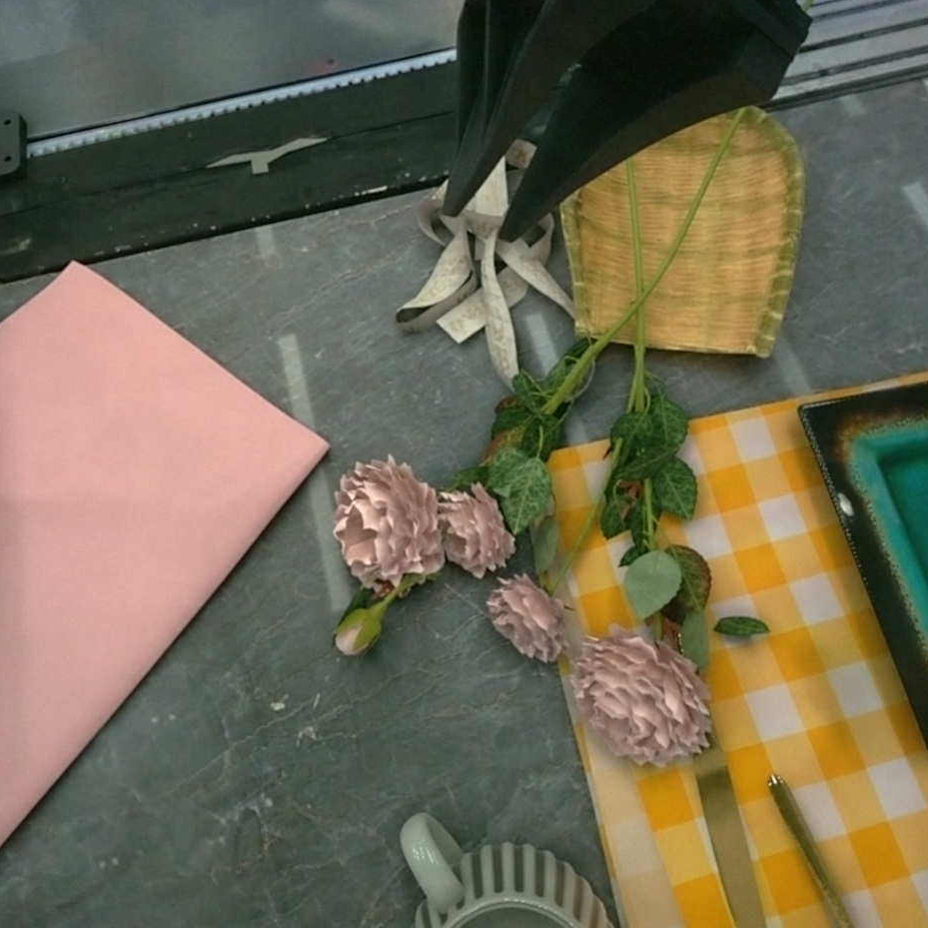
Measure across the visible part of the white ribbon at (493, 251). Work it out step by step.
Real size ≈ 13.1 cm
Opposite edges: (417, 208), (564, 292)
Size in the image = √((564 - 417)² + (292 - 208)²) = 169 px
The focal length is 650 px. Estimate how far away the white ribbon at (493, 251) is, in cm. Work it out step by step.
Distance = focal length × real size / size in the image = 650 × 13.1 / 169 = 50.4 cm
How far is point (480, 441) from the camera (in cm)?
44.6
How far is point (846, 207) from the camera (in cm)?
50.1
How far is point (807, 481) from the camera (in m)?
0.423
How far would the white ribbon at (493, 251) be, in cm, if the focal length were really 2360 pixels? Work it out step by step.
Distance = focal length × real size / size in the image = 2360 × 13.1 / 169 = 182.9 cm
